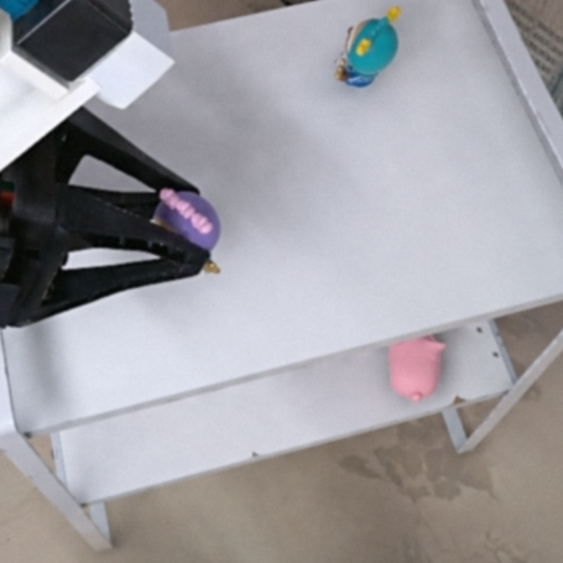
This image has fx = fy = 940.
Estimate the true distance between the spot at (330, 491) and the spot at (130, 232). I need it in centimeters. about 44.0 cm
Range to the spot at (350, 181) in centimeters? about 47.2 cm
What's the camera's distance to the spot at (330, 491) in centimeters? about 74.8 cm
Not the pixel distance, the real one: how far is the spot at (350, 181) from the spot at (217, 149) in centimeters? about 7.0 cm
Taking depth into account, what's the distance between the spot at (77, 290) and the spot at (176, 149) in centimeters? about 12.4 cm
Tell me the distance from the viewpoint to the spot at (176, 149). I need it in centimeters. about 47.5 cm
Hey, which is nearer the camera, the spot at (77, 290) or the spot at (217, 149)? the spot at (77, 290)
